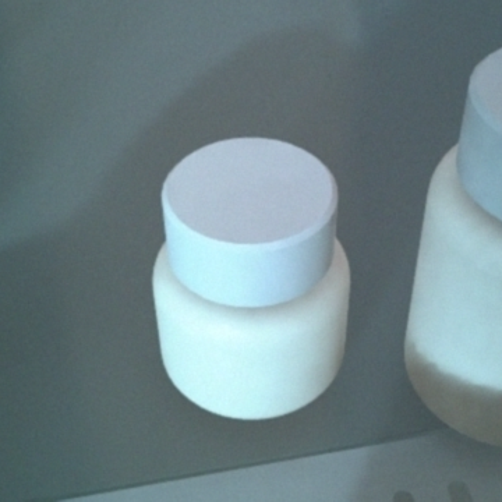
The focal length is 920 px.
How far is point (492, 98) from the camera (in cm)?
14.1
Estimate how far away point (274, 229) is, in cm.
15.4
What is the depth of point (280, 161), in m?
0.167
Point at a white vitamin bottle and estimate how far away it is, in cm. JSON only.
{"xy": [492, 311], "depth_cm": 15.2}
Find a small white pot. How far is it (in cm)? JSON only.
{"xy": [272, 264], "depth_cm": 15.3}
